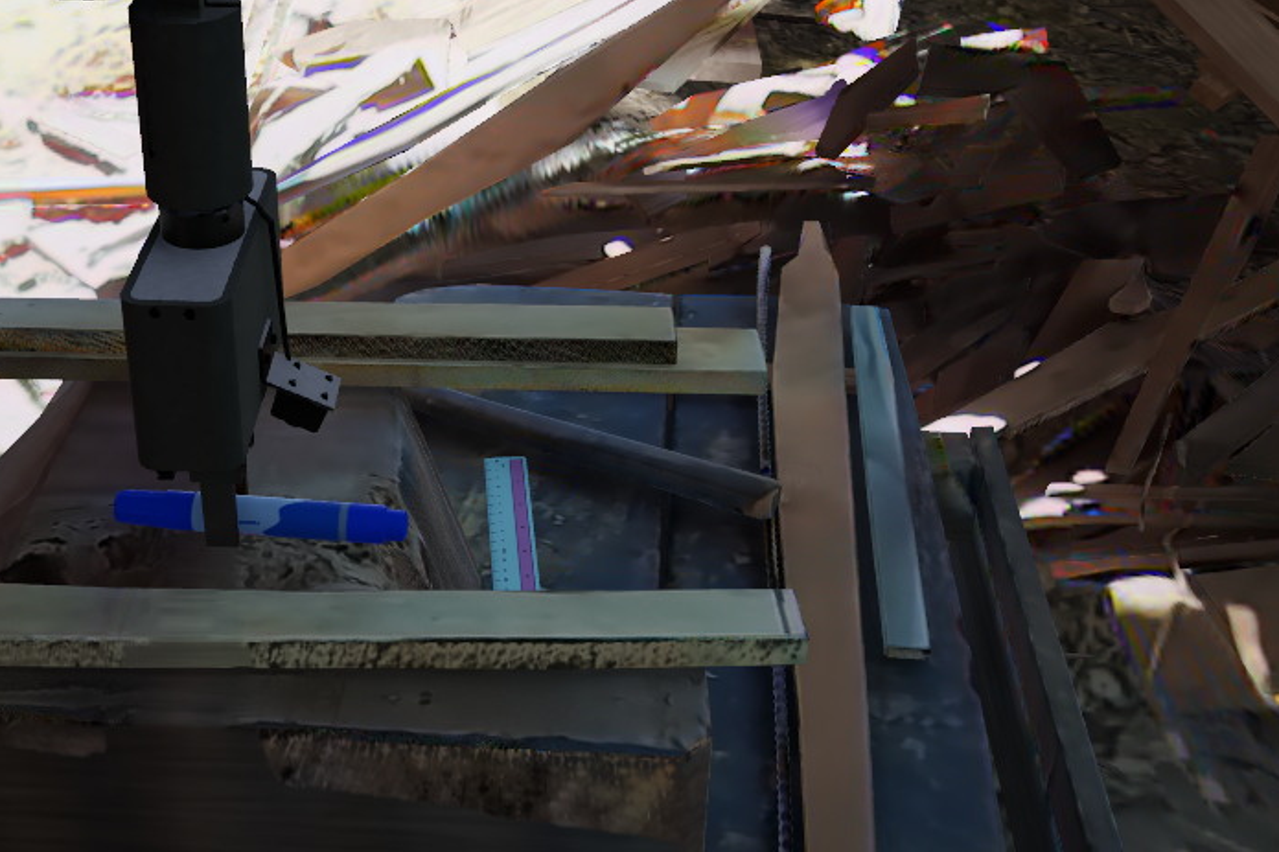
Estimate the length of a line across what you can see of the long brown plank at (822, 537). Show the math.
Real size ≈ 4.9 cm
Opposite edges: (780, 540), (857, 535)
Size in pixels = √((857 − 780)² + (540 − 535)²) = 77 px
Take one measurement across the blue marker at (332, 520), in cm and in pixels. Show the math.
Real size ≈ 8.2 cm
Opposite edges: (237, 514), (408, 526)
Size in pixels = √((408 − 237)² + (526 − 514)²) = 171 px
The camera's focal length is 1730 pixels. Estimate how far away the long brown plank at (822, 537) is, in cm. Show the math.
Distance = focal length × real size / size in pixels = 1730 × 4.9 / 77 = 110.1 cm
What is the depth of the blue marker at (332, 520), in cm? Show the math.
Distance = focal length × real size / size in pixels = 1730 × 8.2 / 171 = 83.0 cm
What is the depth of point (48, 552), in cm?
85.6
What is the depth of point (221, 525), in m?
0.82
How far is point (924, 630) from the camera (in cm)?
101.7
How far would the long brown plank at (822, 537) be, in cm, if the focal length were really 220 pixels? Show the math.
Distance = focal length × real size / size in pixels = 220 × 4.9 / 77 = 14.0 cm
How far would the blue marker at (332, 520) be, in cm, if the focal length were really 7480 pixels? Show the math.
Distance = focal length × real size / size in pixels = 7480 × 8.2 / 171 = 358.7 cm
